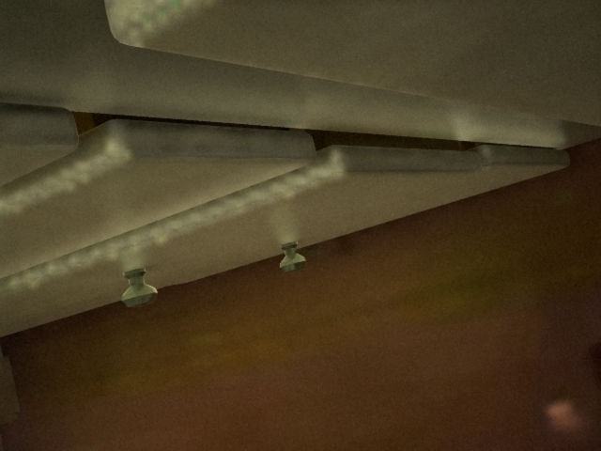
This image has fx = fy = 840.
As far as I can tell, point (26, 163) is 29.7cm from the camera.
When point (117, 126) and point (229, 288) are compared by camera distance, the farther is point (229, 288).
Point (257, 305) is at a depth of 116.3cm.
The range from the camera to point (338, 433) is 110.1cm.
The camera is separated from point (115, 332) by 132.3cm.
